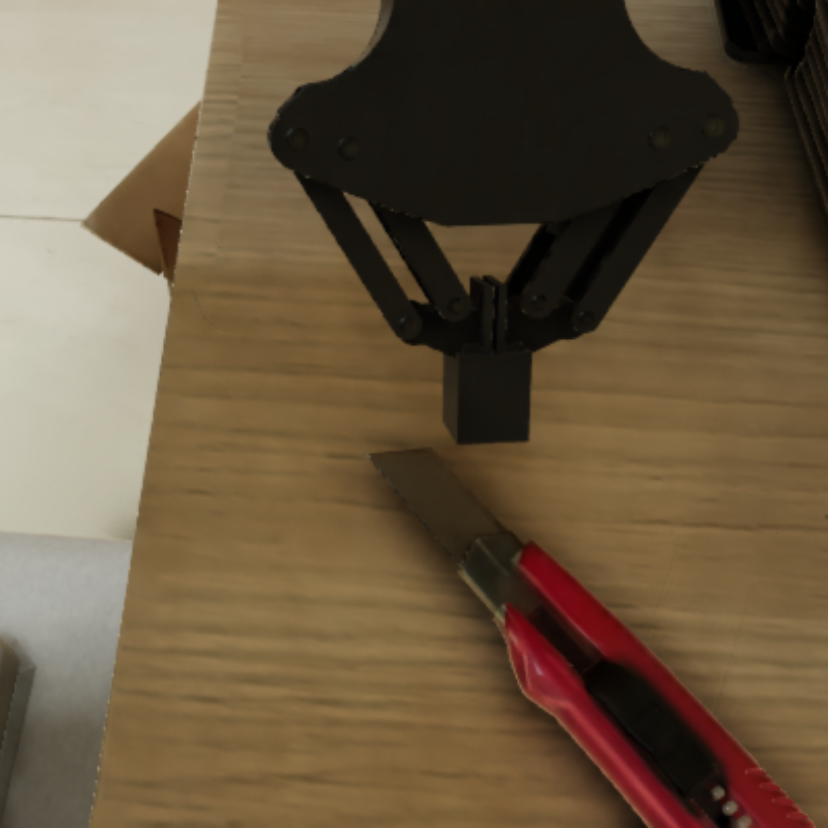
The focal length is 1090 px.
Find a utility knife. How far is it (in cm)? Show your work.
Location: (626, 682)
Edges: (530, 697), (616, 617)
Apparent size = √((616 - 530)² + (697 - 617)²) = 117 px
Physical size ≈ 2.9 cm
Depth = focal length · physical size / apparent size = 1090 · 2.9 / 117 = 27.0 cm
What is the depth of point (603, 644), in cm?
25.6
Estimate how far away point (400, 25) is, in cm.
20.4
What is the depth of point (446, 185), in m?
0.212
